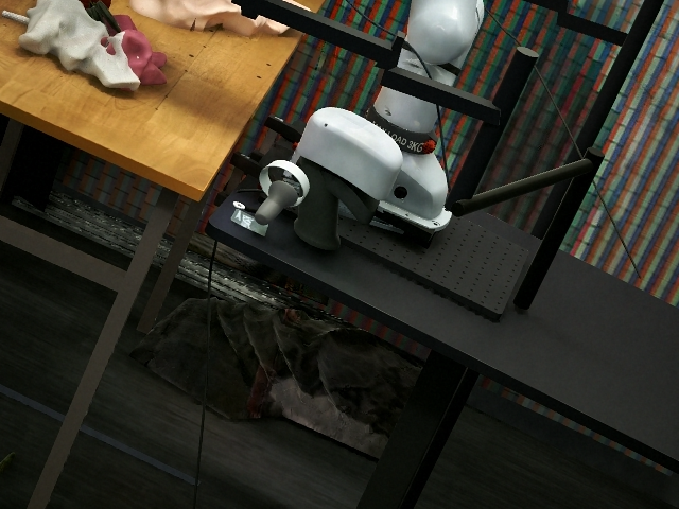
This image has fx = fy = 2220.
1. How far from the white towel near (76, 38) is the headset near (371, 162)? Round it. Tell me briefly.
0.6 m
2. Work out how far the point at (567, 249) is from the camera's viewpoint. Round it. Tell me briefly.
Looks like 5.0 m.
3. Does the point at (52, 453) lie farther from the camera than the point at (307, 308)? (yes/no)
No.
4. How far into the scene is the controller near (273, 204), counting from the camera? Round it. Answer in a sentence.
That's 3.6 m.
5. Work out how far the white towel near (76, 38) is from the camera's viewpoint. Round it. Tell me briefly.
Close to 3.8 m.
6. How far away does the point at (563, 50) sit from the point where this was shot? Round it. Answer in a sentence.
It's about 4.9 m away.
